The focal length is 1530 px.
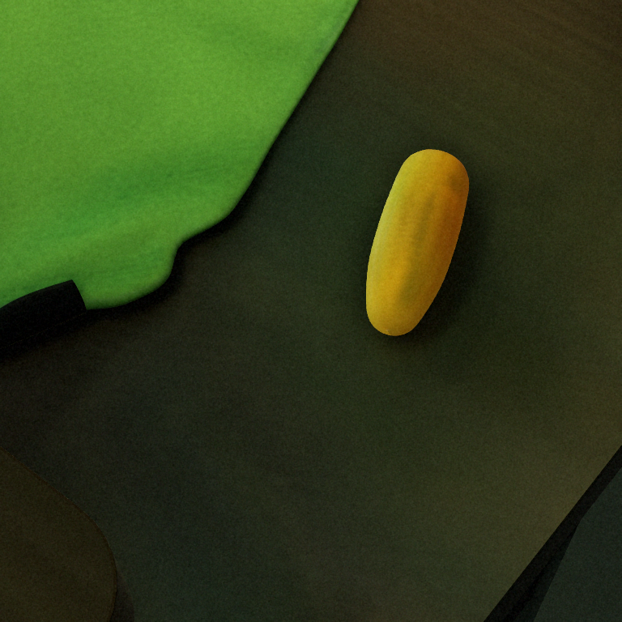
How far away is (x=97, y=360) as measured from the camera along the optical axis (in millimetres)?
362

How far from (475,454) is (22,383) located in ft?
0.353

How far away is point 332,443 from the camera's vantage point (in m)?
0.346

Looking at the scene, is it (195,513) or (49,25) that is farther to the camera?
(49,25)

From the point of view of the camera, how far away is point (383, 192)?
1.255 ft

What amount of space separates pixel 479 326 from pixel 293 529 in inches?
2.62

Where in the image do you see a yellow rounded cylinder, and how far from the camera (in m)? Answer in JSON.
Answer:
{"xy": [429, 227], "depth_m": 0.354}

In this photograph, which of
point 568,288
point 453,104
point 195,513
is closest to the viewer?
point 195,513

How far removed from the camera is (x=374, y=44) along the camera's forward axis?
16.10 inches

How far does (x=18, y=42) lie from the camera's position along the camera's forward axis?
41.6 cm

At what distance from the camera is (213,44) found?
0.410m

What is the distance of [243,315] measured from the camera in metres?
0.366

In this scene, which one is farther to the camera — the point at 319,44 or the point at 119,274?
the point at 319,44

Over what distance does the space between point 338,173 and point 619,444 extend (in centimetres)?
10.1

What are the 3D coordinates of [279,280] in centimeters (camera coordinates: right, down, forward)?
(-0.8, -0.7, 37.1)

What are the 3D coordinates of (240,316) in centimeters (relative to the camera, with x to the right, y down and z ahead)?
(-1.7, 0.1, 36.6)

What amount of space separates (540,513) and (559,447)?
0.67 inches

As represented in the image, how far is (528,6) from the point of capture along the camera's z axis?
41.2cm
